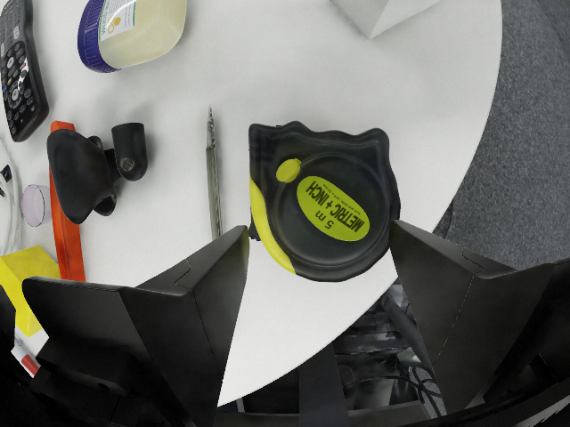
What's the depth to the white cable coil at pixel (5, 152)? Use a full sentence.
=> The depth of the white cable coil at pixel (5, 152) is 17.3 cm.
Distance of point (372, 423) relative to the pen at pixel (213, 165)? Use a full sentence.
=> The straight-line distance between the pen at pixel (213, 165) and point (372, 423) is 57.3 cm.
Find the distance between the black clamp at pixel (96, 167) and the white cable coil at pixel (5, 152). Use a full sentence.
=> The straight-line distance between the black clamp at pixel (96, 167) and the white cable coil at pixel (5, 152) is 16.0 cm.
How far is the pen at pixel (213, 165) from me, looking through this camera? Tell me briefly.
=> The depth of the pen at pixel (213, 165) is 16.5 cm.
